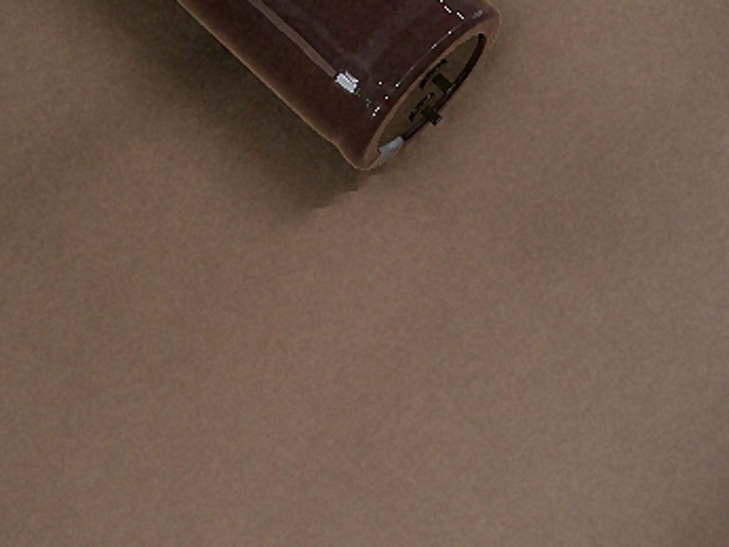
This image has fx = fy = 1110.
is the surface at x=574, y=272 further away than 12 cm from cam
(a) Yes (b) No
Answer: (a)
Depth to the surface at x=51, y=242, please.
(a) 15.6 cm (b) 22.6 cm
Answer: (a)
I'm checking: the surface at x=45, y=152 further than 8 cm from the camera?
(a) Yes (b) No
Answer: (a)
